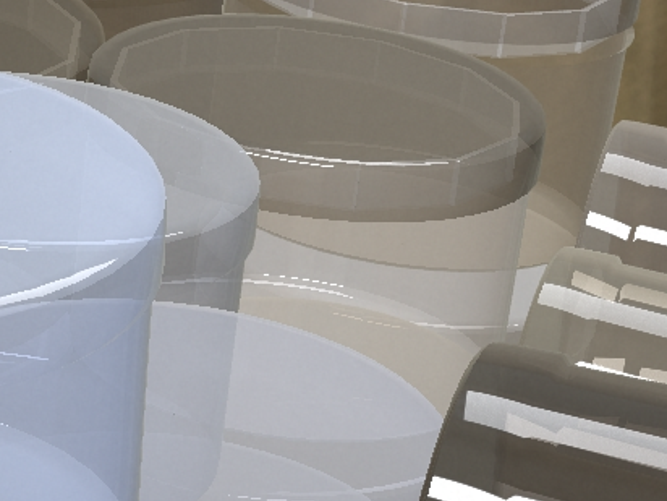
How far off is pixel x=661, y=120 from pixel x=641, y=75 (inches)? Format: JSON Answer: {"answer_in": 0.5}
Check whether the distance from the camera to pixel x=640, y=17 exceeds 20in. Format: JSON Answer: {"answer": true}
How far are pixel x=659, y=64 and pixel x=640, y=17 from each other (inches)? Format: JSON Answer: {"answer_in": 0.5}
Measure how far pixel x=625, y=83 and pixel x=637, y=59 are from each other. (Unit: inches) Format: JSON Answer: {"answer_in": 0.3}
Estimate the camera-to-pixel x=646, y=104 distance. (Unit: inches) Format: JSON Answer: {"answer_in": 37.9}
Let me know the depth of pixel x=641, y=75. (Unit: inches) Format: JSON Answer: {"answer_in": 37.8}
